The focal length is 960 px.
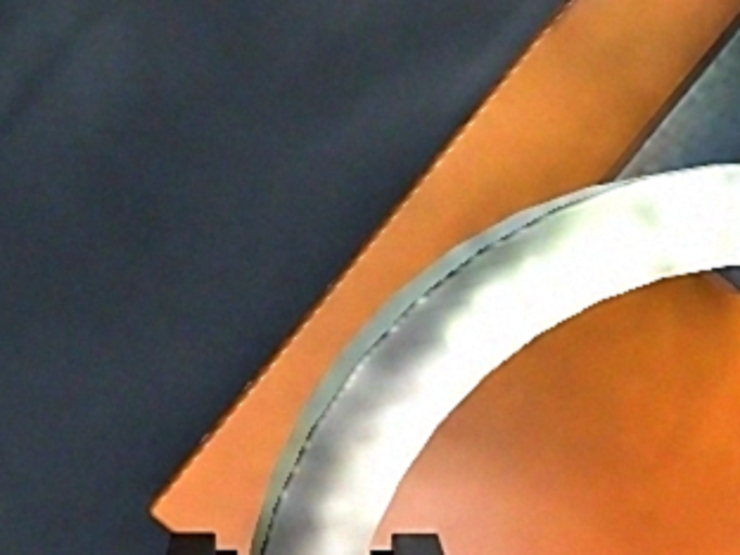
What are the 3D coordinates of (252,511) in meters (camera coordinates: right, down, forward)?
(-0.024, 0.046, 0.189)

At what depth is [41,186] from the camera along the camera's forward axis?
0.192 m

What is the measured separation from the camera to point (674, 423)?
19.5cm

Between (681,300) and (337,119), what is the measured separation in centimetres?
7.5

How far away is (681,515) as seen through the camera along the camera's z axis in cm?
19.6

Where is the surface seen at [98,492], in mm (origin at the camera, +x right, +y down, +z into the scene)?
(-56, 45, 195)

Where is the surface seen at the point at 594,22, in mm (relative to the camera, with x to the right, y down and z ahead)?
(42, -49, 191)

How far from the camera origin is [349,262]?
0.628 ft

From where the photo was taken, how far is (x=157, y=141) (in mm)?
193

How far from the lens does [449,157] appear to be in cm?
19.0

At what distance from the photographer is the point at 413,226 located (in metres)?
0.190

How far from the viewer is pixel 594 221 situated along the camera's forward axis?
8.8 centimetres

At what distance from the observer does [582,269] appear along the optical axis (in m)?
0.088
